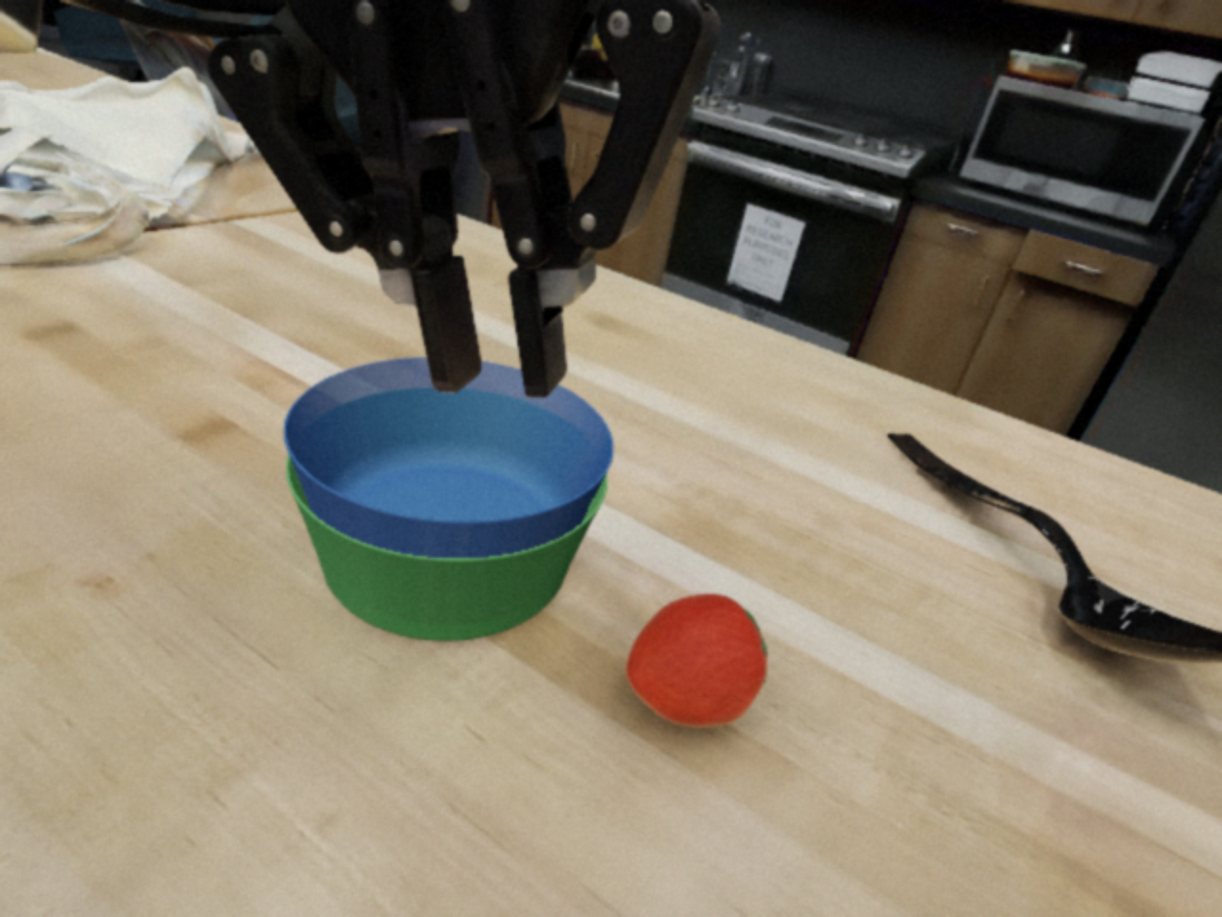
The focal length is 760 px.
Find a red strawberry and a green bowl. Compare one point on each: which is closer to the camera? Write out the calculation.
Red strawberry: pixel (673, 677), depth ≈ 23.9 cm
Green bowl: pixel (470, 614), depth ≈ 26.7 cm
Compare the depths: 23.9 < 26.7
Closer to the camera: red strawberry
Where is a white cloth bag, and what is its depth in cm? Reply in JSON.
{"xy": [157, 151], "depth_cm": 61.2}
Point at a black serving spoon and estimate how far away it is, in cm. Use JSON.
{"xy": [1117, 621], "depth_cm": 34.8}
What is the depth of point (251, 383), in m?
0.41
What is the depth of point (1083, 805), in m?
0.26
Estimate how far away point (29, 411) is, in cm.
35.9
